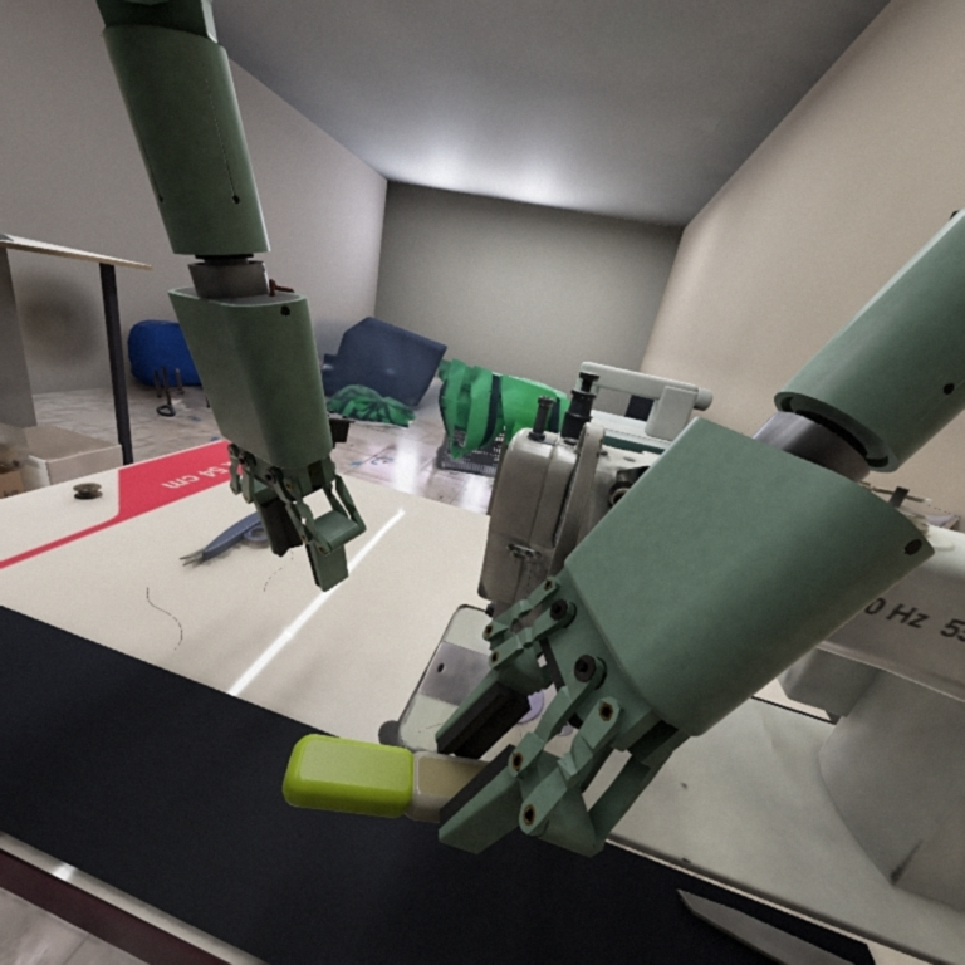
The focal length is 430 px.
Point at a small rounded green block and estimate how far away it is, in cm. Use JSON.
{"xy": [338, 777], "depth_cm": 19.0}
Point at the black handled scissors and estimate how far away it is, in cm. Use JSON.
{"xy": [735, 926], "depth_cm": 23.9}
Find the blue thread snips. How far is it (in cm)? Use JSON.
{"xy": [226, 543], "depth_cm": 47.0}
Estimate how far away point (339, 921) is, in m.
0.213
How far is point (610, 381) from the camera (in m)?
1.641
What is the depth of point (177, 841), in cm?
23.0
